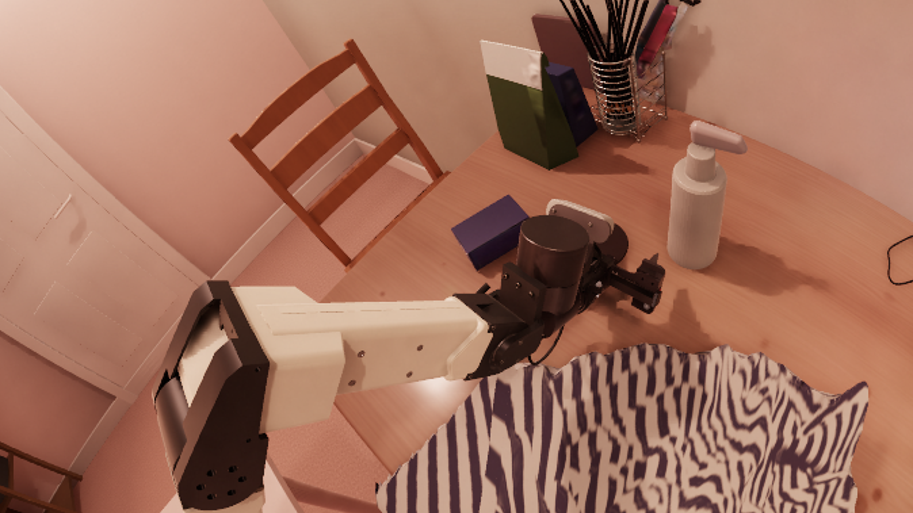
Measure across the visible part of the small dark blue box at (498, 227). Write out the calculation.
Physical size ~ 10.6 cm
Edges: (463, 250), (525, 211)
Apparent size = sqrt((525 - 463)**2 + (250 - 211)**2) = 73 px
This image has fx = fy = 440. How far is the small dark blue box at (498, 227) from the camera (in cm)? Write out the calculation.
Depth = focal length * physical size / apparent size = 440 * 10.6 / 73 = 63.9 cm
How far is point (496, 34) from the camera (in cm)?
86.2
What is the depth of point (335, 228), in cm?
206.4
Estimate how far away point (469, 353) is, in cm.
34.8
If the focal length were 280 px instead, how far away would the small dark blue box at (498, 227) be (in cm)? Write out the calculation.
Depth = focal length * physical size / apparent size = 280 * 10.6 / 73 = 40.7 cm
